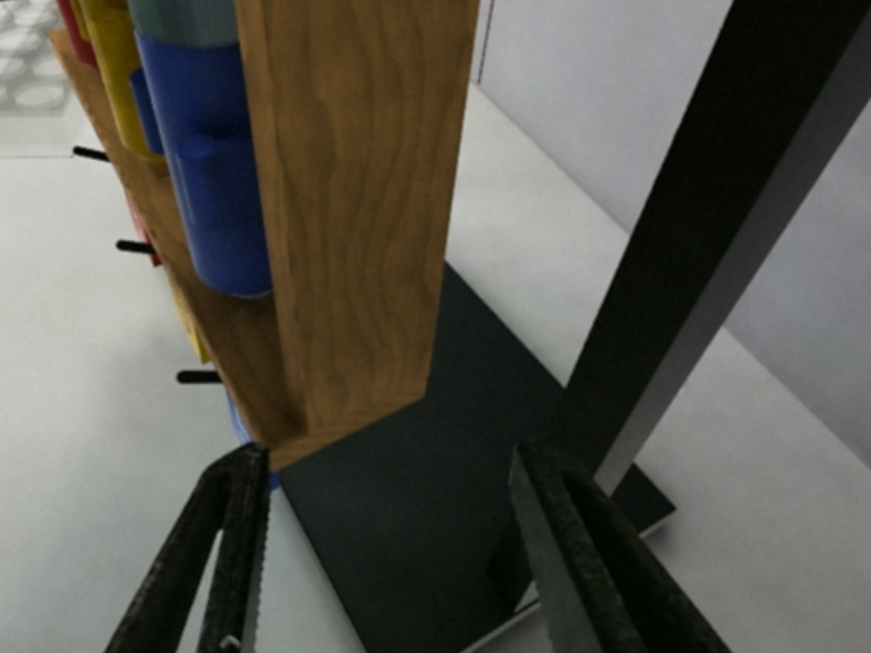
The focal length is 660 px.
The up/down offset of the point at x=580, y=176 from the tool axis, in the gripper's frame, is 2.2 inches down.
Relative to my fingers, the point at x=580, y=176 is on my right.
